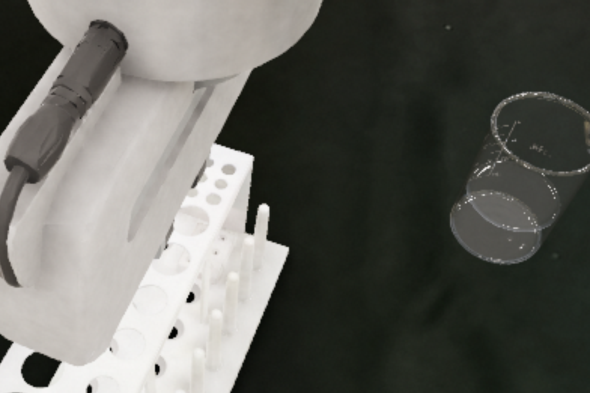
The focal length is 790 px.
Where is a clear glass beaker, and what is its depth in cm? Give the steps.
Pixel: (523, 193)
Edge pixels: (464, 248), (574, 102)
Apparent size = sqrt((574 - 464)**2 + (248 - 102)**2) = 183 px
True size ~ 11.4 cm
Distance from the camera = focal length * true size / apparent size = 790 * 11.4 / 183 = 49.2 cm
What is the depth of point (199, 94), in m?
0.249
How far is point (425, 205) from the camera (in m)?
0.566
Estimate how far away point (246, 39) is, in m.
0.200
